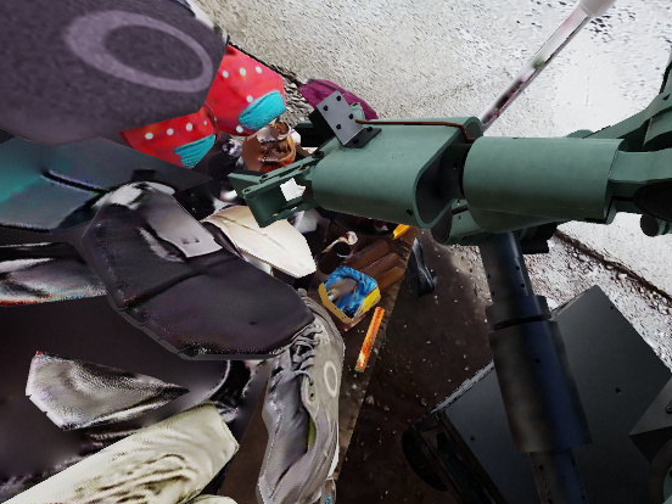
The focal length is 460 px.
Quick sanity check: the streaked grey strip at pixel (51,264) more than 9 inches out from the camera? Write 1 for yes and 0 for no.
1

Quick sanity check: the spot at pixel (566,325) more than 20 inches out from the camera? Write 1 for yes and 0 for no.
1

Quick sanity check: the pale grey wedge at pixel (50,385) more than 40 inches out from the camera? Write 1 for yes and 0 for no.
0

Quick sanity check: the small orange cylinder at pixel (363,354) more than 10 inches out from the camera? Write 1 for yes and 0 for no.
1

Quick sanity check: the spot at pixel (9,42) more than 7.1 inches out from the camera? Write 1 for yes and 0 for no.
1

Quick sanity check: the spot at pixel (252,297) more than 10 inches out from the camera? Write 1 for yes and 0 for no.
1

Can you tell if the spot at pixel (587,388) is more than 50 inches away from the camera? Write 1 for yes and 0 for no.
0

What's the spatial distance between the small orange cylinder at pixel (363,354) and the pale grey wedge at pixel (50,385), in inches? Leave out the unit.
15.0

